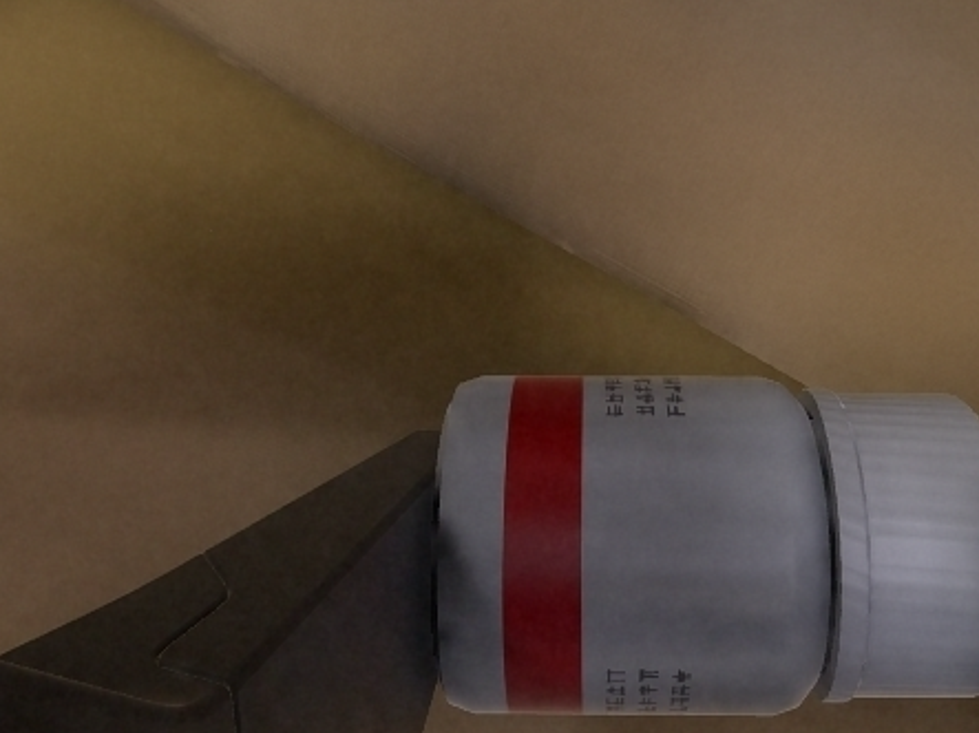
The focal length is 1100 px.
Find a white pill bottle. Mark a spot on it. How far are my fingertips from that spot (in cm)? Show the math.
Where the fingertips would meet: pixel (681, 485), depth ≈ 10.8 cm
White pill bottle: pixel (619, 522), depth ≈ 8.8 cm
Ahead = object depth - fingertip depth = 8.8 - 10.8 = -2.0 cm
Right of the fingertips ≈ -0.7 cm
Down from the fingertips ≈ -0.2 cm
Total distance = √(ahead² + right² + down²) = √((-2.0)² + (-0.7)² + (-0.2)²) = 2.1 cm
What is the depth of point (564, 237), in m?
0.175
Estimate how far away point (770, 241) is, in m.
0.161
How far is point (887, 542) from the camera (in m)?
0.089
